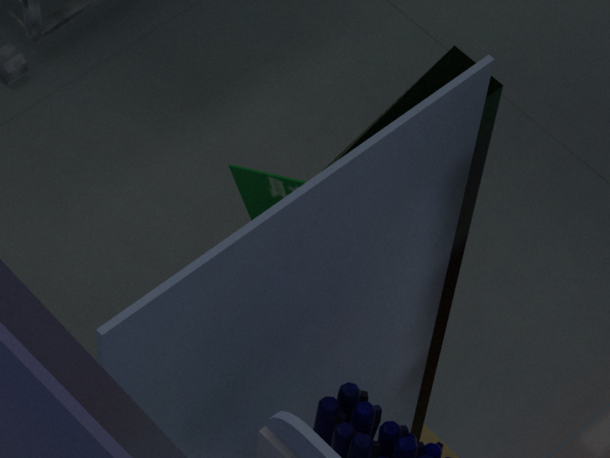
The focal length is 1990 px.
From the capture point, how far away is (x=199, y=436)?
1021mm

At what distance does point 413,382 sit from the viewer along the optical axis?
47.57 inches

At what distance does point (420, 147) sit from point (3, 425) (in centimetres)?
38.3

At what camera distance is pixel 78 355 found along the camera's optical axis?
76.2 centimetres

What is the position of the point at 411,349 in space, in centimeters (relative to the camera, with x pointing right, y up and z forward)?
(6.2, -7.0, 116.6)

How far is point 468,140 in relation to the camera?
101.9 centimetres

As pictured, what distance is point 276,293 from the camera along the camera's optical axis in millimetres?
971

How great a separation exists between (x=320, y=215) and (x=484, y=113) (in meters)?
0.126

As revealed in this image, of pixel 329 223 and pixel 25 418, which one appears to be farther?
pixel 329 223

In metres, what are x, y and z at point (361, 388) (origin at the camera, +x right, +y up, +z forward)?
(0.033, -0.092, 1.149)

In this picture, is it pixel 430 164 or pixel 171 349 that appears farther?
pixel 430 164

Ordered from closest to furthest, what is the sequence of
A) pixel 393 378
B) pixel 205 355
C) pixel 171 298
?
1. pixel 171 298
2. pixel 205 355
3. pixel 393 378

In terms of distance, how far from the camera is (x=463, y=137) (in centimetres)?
101.2

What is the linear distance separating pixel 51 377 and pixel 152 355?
324mm

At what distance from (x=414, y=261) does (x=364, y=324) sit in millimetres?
45

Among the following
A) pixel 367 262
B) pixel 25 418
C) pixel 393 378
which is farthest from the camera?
pixel 393 378

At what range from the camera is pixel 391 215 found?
3.321 feet

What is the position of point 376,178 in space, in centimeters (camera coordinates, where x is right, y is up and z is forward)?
(3.5, 2.5, 96.8)

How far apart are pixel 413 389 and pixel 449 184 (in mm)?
213

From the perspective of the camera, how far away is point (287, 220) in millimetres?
925

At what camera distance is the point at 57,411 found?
0.596 meters

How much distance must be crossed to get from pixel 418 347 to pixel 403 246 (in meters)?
0.136

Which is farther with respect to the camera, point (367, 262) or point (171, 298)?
point (367, 262)
